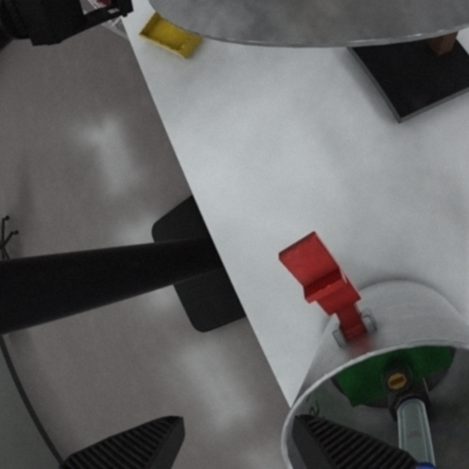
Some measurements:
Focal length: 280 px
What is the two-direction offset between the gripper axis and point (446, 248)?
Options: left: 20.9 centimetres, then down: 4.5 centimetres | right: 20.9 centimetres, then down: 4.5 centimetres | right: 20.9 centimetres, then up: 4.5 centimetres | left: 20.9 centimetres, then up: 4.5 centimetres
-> right: 20.9 centimetres, then up: 4.5 centimetres
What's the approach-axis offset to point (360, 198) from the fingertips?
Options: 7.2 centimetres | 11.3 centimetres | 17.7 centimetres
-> 17.7 centimetres
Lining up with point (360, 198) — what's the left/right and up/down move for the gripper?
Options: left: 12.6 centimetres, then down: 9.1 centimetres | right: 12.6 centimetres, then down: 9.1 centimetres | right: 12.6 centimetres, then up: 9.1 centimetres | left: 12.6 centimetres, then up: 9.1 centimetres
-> right: 12.6 centimetres, then up: 9.1 centimetres
